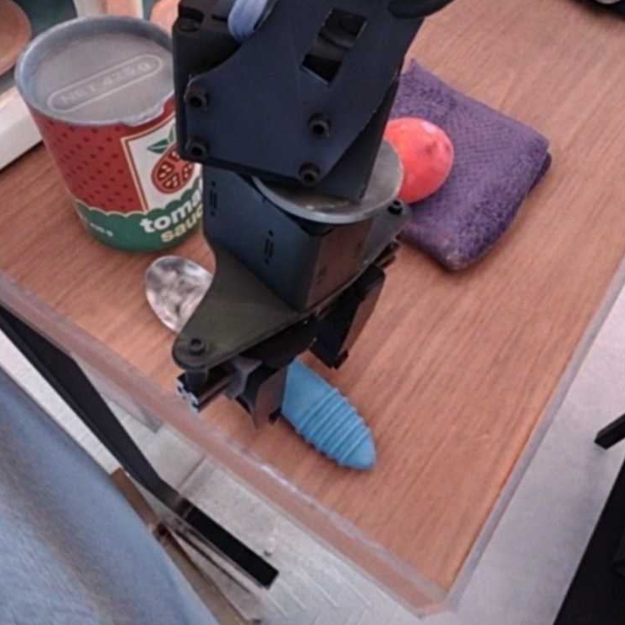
proximity winner the spot at pixel (618,498) vs the blue handled metal spoon at (320,412):
blue handled metal spoon at (320,412)
the spot at pixel (106,518) depth (cm):
49.9
the spot at pixel (405,1) to the blue handled metal spoon at (320,412) dist (cm):
16.6
the spot at pixel (287,254) or the spot at pixel (622,378) farther away:
spot at pixel (622,378)
the spot at pixel (594,562) or the spot at pixel (405,1) nearer camera:
spot at pixel (405,1)
